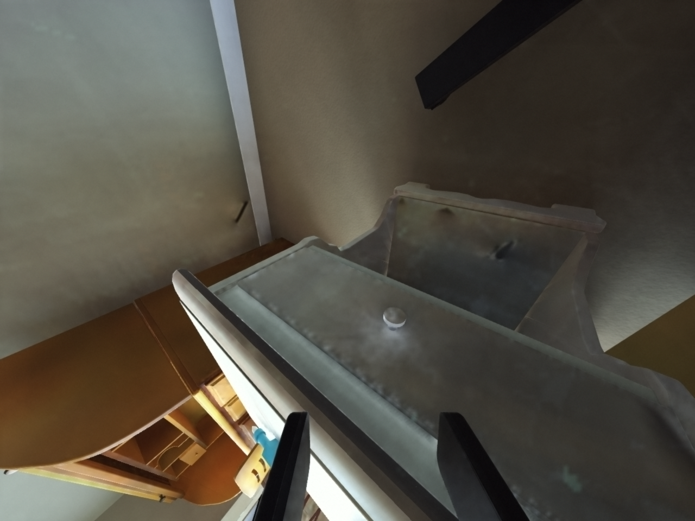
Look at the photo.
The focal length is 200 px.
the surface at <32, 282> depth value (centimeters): 70.6
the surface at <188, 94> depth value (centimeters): 81.8
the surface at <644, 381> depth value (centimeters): 18.3
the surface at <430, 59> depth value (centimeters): 52.7
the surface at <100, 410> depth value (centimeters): 55.7
